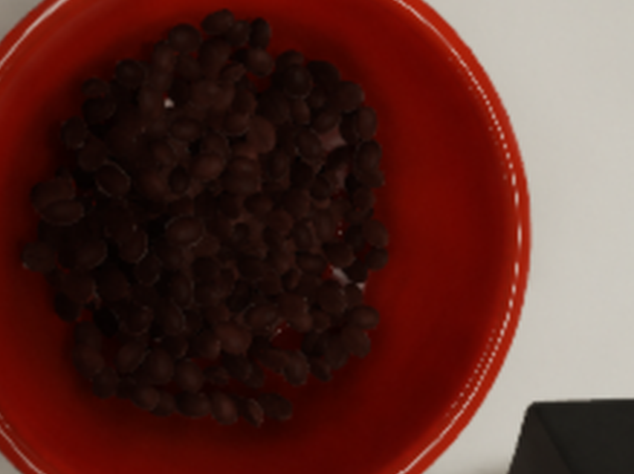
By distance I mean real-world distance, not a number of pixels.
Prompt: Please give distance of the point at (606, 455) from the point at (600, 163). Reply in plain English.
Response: Straight-line distance, the point at (606, 455) to the point at (600, 163): 11 inches.

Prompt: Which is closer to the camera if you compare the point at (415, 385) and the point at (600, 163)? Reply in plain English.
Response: Weighing the point at (415, 385) against the point at (600, 163) for camera distance, the nearer is the point at (415, 385).

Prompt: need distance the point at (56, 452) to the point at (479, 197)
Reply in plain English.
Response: The 3D distance between the point at (56, 452) and the point at (479, 197) comes to 5 inches.

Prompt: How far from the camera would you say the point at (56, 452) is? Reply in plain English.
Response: The z-distance from the camera to the point at (56, 452) is 9 inches.

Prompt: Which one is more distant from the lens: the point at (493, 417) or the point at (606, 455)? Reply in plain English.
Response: Of the point at (493, 417) and the point at (606, 455), the more remote from the camera is the point at (493, 417).

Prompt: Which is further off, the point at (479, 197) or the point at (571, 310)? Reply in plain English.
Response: In this photo, of the point at (479, 197) and the point at (571, 310), the more distant one is the point at (571, 310).

